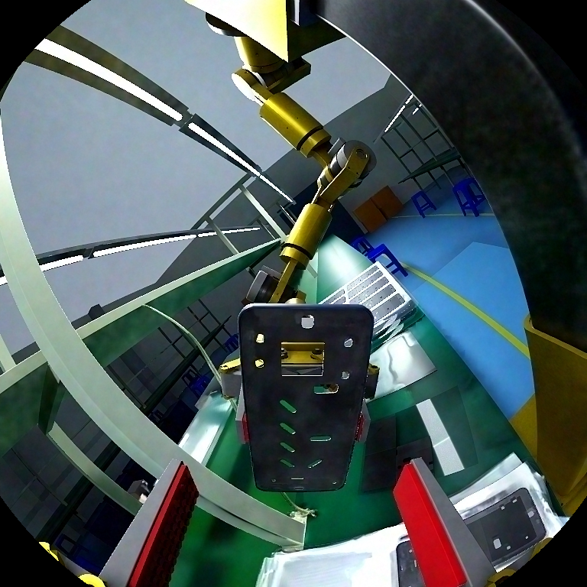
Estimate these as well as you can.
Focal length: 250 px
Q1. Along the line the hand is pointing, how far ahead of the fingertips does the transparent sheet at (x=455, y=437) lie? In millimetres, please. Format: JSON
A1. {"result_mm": 140}

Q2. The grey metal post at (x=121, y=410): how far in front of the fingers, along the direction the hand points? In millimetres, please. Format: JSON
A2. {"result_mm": 107}

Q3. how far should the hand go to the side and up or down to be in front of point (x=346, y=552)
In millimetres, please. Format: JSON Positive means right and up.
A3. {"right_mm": 67, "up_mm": -274}

